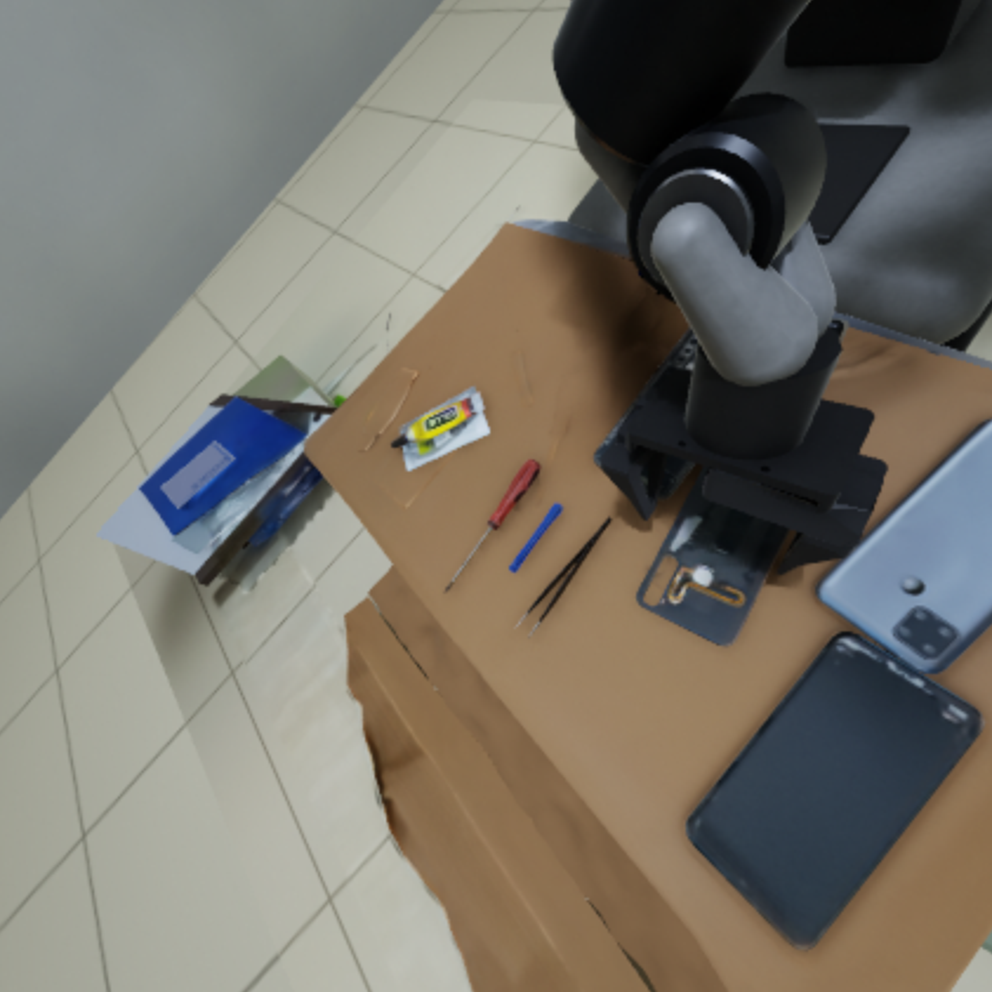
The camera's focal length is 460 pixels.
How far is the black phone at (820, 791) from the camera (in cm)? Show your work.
Real size ≈ 16.5 cm
Endpoints: (741, 895), (916, 669)
Size in pixels = sqrt((916 - 741)^2 + (895 - 669)^2) = 286 px
Depth = focal length * real size / size in pixels = 460 * 16.5 / 286 = 26.5 cm
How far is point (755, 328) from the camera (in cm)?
17.4
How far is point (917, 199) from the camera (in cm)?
43.8
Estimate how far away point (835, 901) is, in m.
0.249
